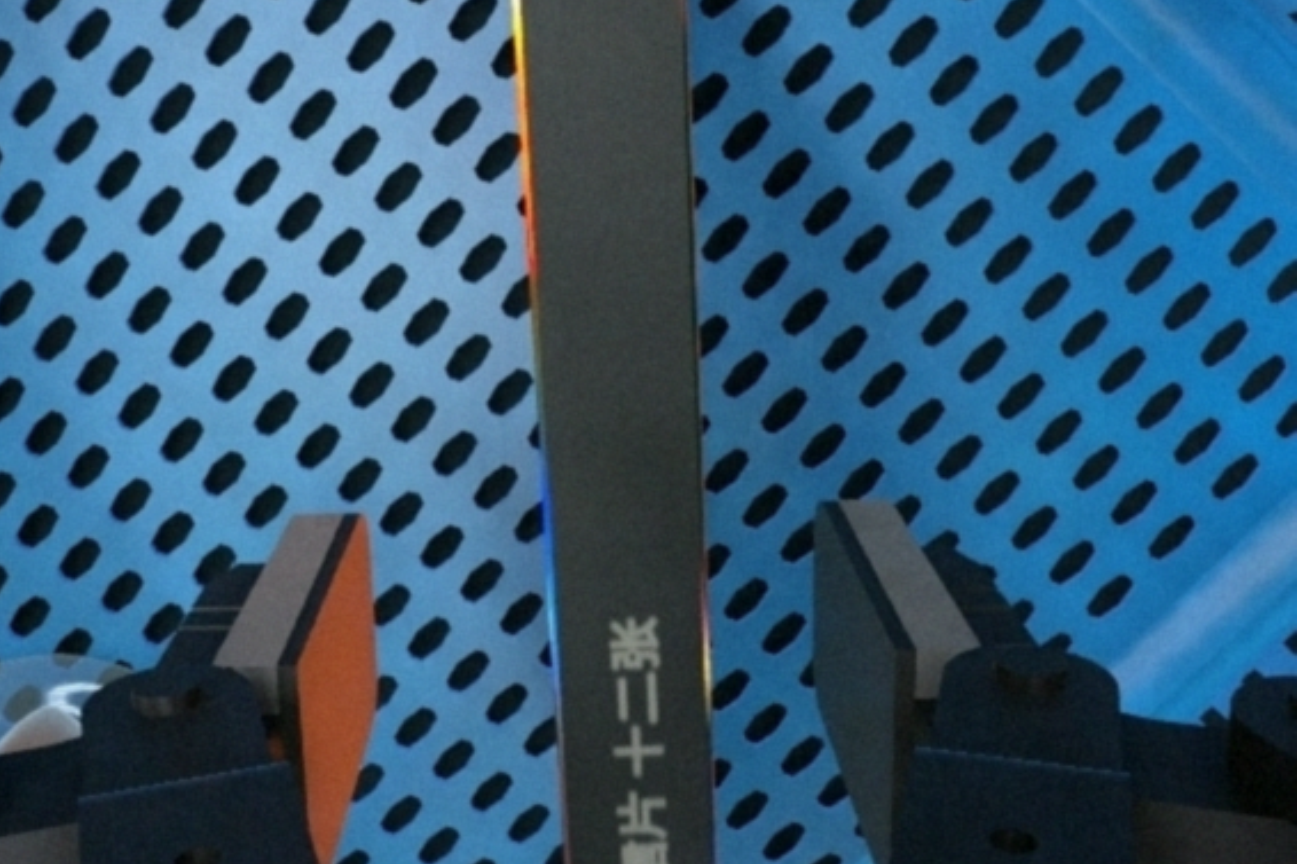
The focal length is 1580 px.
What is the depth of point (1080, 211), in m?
0.212
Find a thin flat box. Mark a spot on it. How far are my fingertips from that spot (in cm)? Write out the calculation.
Where the fingertips would meet: at (594, 617), depth ≈ 15.4 cm
Thin flat box: at (592, 436), depth ≈ 12.0 cm
Ahead = object depth - fingertip depth = 12.0 - 15.4 = -3.4 cm
Right of the fingertips ≈ -0.1 cm
Down from the fingertips ≈ -2.0 cm
Distance = √(ahead² + right² + down²) = √((-3.4)² + (-0.1)² + (-2.0)²) = 3.9 cm
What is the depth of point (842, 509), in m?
0.149
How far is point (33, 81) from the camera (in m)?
0.209
